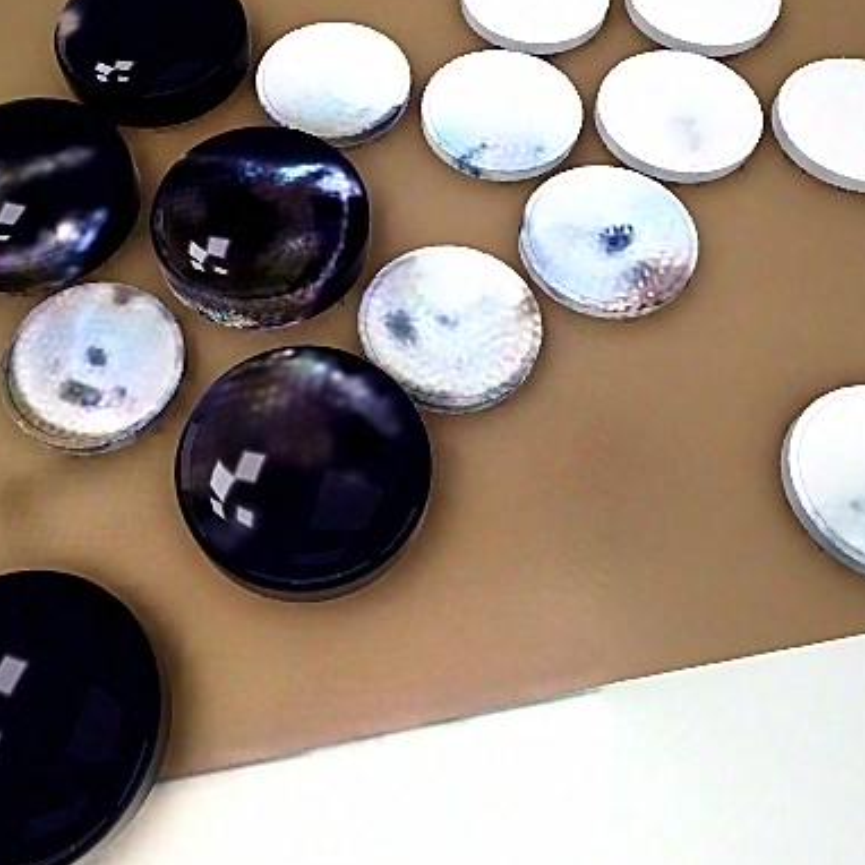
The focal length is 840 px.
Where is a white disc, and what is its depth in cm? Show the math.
Location: (132, 370)
Edge pixels: (9, 410), (178, 326)
Size in the image = √((178 − 9)² + (410 − 326)²) = 189 px
True size ≈ 4.9 cm
Distance from the camera = focal length × true size / size in the image = 840 × 4.9 / 189 = 21.8 cm
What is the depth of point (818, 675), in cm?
19.2
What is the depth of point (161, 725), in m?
0.181
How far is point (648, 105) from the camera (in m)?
0.263
